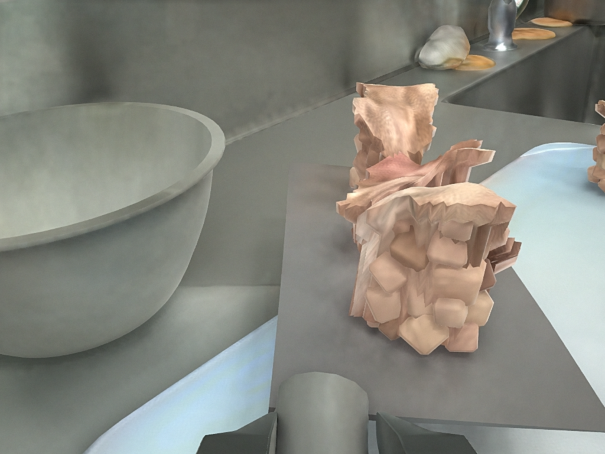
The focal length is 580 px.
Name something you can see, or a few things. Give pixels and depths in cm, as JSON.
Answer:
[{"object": "grey scrubber", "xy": [445, 55], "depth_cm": 69.1}, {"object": "chrome tap", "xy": [504, 11], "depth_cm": 74.5}]

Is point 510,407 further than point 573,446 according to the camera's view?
No

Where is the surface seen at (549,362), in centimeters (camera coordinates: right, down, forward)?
(7.3, 4.0, 17.2)

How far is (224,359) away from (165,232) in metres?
0.057

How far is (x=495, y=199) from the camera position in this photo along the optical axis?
144 mm

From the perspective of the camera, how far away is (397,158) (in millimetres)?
241

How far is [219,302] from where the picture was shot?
0.293 meters

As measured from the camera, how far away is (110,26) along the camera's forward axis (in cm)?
40.1

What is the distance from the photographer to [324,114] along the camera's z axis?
0.562 meters

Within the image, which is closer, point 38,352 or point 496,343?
point 496,343

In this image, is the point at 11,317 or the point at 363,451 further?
the point at 11,317

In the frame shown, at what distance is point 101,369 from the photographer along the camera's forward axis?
0.254 metres

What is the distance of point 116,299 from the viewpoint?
23.7cm

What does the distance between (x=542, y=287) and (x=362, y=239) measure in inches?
5.46

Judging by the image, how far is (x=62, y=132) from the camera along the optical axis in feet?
1.113

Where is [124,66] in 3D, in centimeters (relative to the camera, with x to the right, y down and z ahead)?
(-12.7, -11.5, 41.7)

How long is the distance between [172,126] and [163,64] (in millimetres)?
141

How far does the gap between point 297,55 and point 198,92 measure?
4.90 inches
